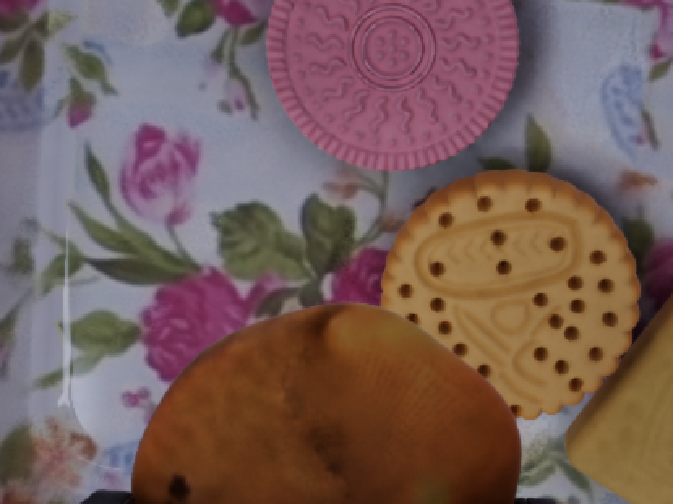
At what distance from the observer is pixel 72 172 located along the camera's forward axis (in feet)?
0.819

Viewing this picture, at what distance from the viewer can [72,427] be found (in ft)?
0.871

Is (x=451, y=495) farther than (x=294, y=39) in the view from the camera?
No

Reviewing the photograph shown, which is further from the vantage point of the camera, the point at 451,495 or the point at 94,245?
the point at 94,245

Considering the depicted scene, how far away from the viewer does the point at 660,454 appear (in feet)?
0.812

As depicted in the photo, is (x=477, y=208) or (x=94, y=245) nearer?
(x=477, y=208)

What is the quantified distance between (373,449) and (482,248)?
103mm

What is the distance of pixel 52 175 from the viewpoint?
0.248 metres

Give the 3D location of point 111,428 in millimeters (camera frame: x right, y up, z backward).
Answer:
(-47, -36, -265)

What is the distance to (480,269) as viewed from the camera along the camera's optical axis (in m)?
0.237

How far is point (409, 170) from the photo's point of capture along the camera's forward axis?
9.63 inches

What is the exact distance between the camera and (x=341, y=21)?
0.747 ft

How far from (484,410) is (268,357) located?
2.4cm

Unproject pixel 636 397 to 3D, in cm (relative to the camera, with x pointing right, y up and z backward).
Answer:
(5.7, -2.8, -24.5)

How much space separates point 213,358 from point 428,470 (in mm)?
27

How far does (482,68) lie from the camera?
0.750 ft
